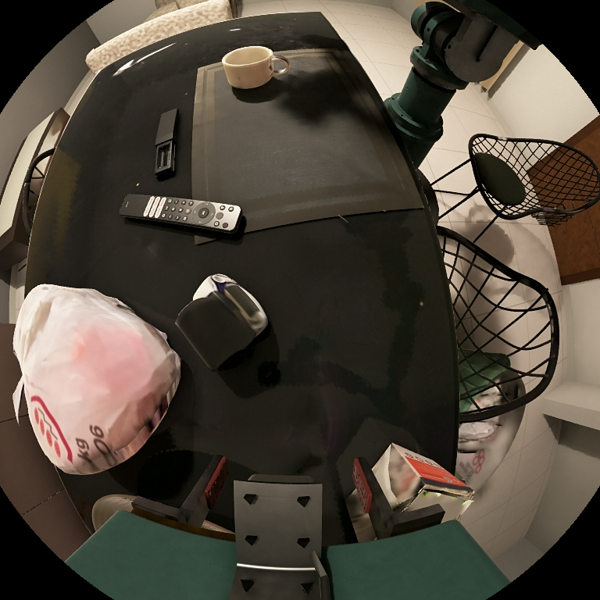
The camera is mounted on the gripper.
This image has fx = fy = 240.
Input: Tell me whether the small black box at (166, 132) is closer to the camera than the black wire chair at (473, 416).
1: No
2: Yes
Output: 2
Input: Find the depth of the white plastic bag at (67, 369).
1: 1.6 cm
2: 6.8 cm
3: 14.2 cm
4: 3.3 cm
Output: 3
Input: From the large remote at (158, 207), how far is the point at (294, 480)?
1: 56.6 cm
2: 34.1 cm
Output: 2
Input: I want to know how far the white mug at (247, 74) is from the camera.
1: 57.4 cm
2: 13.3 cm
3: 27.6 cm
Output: 3
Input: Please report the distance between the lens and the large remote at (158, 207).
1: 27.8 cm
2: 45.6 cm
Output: 1
